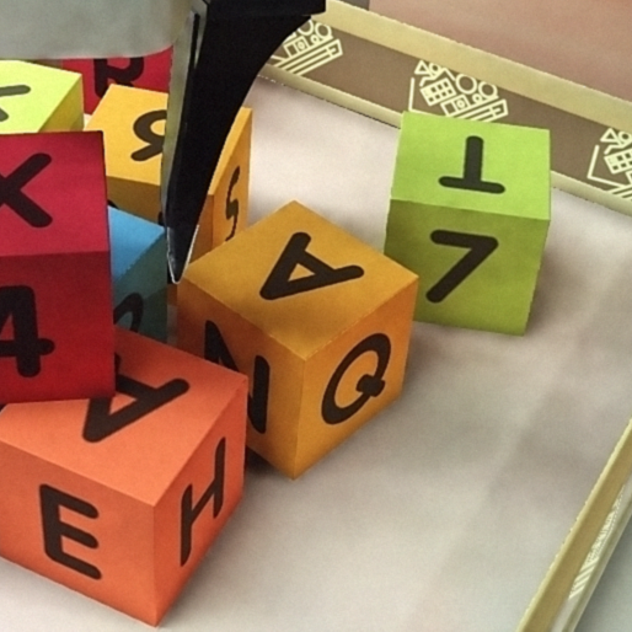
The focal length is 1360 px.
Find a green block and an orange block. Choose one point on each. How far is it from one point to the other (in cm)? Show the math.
Green block: pixel (465, 271), depth: about 43.7 cm
Orange block: pixel (134, 537), depth: about 33.7 cm
Difference across the image: about 11.5 cm
Depth difference = 43.7 - 33.7 = 10.0 cm
Distance = sqrt(difference across the image^2 + depth difference^2) = sqrt(11.5^2 + 10.0^2) = 15.2 cm
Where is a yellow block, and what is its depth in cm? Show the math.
Location: (263, 292)
Edges: (233, 237), (376, 415)
Size in pixels = sqrt((376 - 233)^2 + (415 - 237)^2) = 228 px
Physical size: about 7.1 cm
Distance from the camera = focal length * physical size / size in pixels = 1360 * 7.1 / 228 = 42.4 cm
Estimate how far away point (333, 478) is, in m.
0.400
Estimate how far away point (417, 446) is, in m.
0.412
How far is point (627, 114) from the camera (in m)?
0.483
